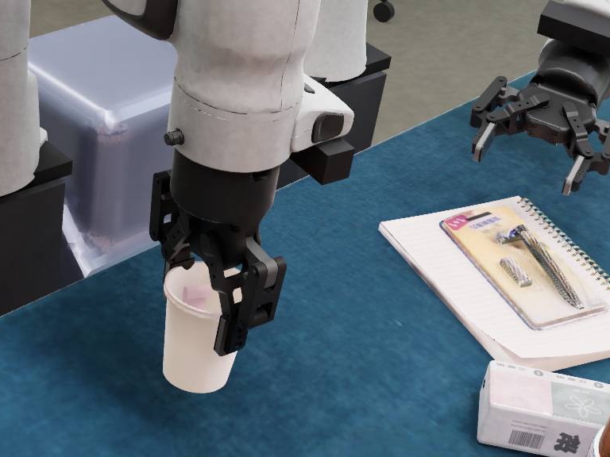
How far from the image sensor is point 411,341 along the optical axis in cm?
116.8

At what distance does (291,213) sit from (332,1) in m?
0.320

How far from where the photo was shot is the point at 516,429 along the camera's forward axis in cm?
105.1

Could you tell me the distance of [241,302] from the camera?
90.1 centimetres

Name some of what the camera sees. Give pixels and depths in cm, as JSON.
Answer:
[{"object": "yellow razor package", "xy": [555, 296], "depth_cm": 123.9}]

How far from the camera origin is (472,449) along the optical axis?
106.0cm

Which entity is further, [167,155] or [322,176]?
[167,155]

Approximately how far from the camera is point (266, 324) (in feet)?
3.784

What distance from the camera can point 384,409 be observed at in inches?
42.67

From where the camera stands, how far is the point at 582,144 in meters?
1.229

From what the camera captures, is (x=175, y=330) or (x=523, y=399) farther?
(x=523, y=399)

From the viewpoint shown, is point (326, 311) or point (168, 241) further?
point (326, 311)

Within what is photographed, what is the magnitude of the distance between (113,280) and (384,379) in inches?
10.51

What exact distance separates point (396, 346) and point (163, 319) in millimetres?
214

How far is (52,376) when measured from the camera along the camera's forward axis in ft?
3.450

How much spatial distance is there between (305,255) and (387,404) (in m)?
0.218

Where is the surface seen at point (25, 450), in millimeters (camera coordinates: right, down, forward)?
(-215, 171, 979)

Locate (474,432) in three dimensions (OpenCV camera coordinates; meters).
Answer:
(0.145, 0.174, 1.079)
